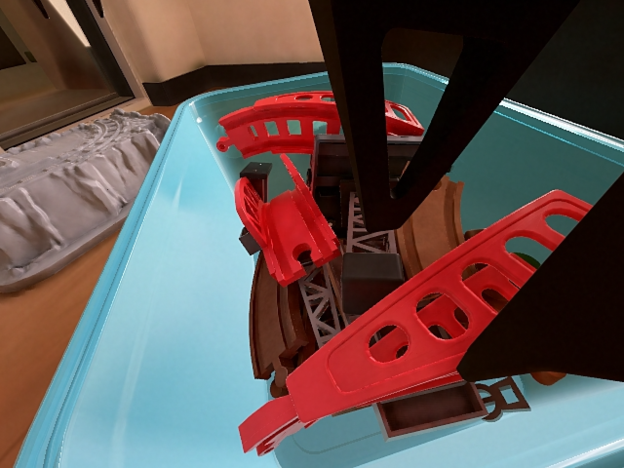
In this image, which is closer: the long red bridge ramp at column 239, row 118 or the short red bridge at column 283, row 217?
In the depth comparison of the long red bridge ramp at column 239, row 118 and the short red bridge at column 283, row 217, the closer one is the short red bridge.

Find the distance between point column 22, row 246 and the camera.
Along the camera's viewing axis, point column 22, row 246 is 11.2 inches out.

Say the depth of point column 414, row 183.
The z-distance from the camera to point column 414, row 183 is 3.4 inches.

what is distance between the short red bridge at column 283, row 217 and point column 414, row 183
Point column 414, row 183 lies at a distance from the short red bridge at column 283, row 217 of about 4.6 inches.

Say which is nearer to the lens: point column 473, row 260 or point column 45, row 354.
When point column 473, row 260 and point column 45, row 354 are compared by distance to the camera, the closer is point column 473, row 260.

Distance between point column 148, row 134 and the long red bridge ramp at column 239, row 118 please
The segment joining point column 148, row 134 and the long red bridge ramp at column 239, row 118 has a length of 8.6 inches.

